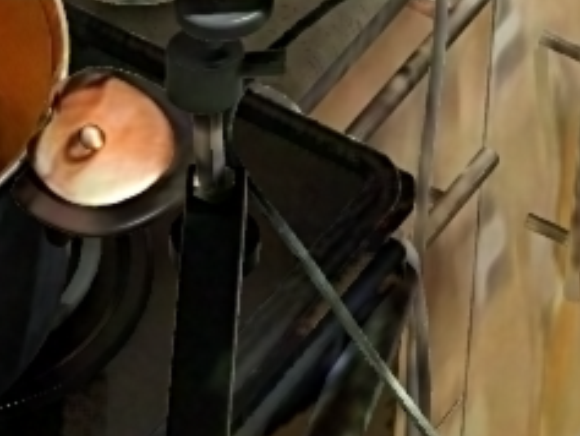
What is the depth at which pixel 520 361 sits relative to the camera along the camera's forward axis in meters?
2.984

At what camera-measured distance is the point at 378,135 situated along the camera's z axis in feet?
8.721

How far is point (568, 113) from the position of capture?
2888 millimetres

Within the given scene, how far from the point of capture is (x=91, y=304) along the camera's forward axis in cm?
229.6

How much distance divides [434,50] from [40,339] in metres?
0.339

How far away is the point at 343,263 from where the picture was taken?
2.319 m

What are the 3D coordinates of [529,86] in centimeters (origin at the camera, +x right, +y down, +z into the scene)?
(11.9, -6.5, 281.8)

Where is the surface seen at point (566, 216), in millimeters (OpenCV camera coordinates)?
(144, -1, 2953)

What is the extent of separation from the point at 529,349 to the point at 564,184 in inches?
4.23

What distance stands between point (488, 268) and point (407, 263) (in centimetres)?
48.8

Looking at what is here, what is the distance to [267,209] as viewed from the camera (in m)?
1.893

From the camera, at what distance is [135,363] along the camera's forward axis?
7.469 feet

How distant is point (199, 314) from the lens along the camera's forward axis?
183.0 cm

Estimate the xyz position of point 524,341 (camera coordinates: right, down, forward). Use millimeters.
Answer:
(124, 65, 2978)

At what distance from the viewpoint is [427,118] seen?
2550mm
